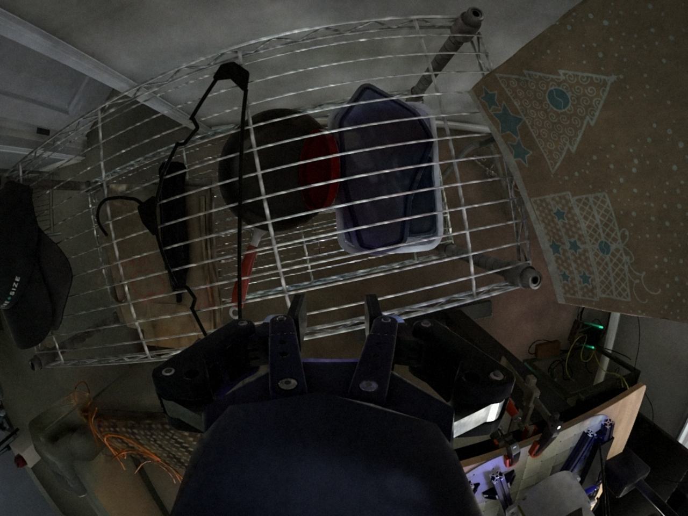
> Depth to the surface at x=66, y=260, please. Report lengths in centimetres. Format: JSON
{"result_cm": 34.4}
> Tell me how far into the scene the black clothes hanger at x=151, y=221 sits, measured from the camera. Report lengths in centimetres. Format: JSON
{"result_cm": 33.6}
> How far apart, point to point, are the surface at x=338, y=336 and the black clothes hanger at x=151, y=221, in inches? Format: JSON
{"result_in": 46.6}
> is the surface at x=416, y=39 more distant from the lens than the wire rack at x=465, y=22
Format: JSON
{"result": true}
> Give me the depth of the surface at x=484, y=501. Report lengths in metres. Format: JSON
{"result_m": 0.453}
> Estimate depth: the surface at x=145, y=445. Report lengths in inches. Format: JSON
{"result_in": 32.5}
